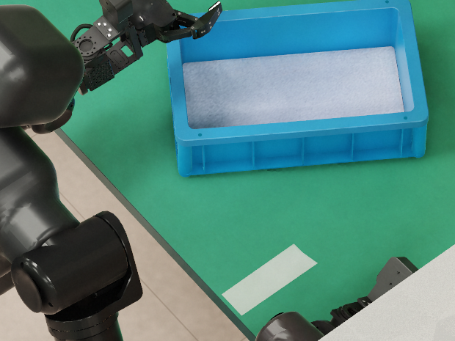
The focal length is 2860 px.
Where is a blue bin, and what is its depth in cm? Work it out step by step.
Position in the image: (220, 150)
Edge pixels: (170, 96), (422, 75)
Span in the image = sqrt((422 - 170)**2 + (96 - 75)**2) = 253 px
True span ~ 38.2 cm
Depth = focal length * true span / span in the image = 2860 * 38.2 / 253 = 431.8 cm
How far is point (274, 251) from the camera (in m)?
4.25
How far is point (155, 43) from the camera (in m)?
4.49
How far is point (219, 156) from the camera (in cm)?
432.9
